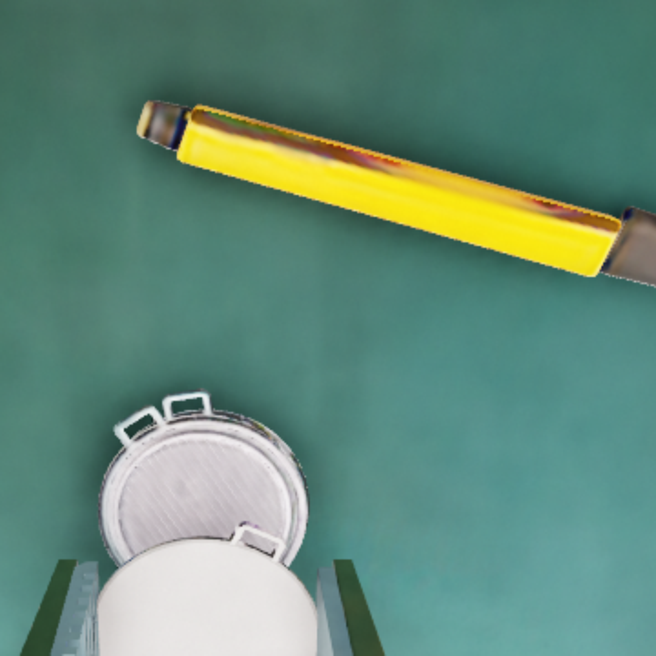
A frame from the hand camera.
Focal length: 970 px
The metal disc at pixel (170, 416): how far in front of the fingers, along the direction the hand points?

It's 21 mm.

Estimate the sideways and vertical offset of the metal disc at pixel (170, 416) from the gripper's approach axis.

It's 7 mm to the left and 32 mm up in the gripper's frame.

